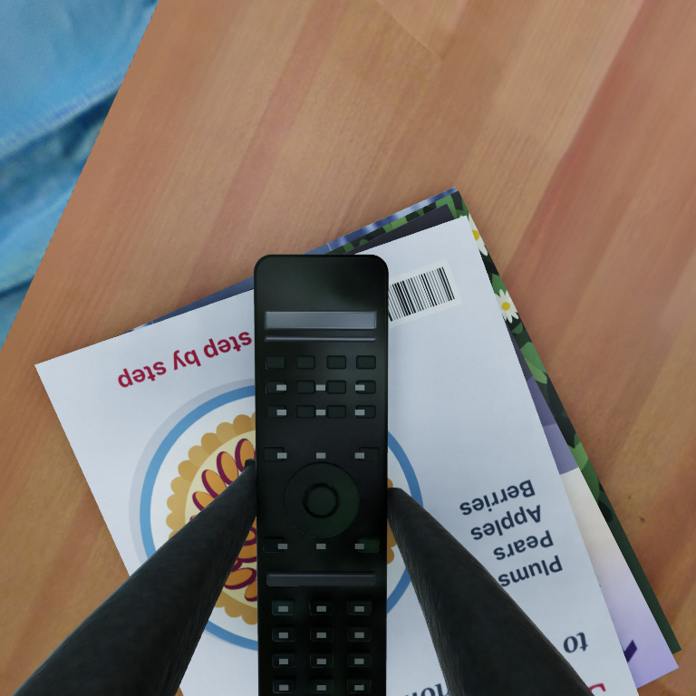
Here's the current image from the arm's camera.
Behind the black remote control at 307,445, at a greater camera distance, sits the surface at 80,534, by 6.4 cm.
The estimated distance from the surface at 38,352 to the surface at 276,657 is 18.0 cm.
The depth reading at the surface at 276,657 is 9.6 cm.
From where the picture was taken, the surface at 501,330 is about 14.3 cm away.
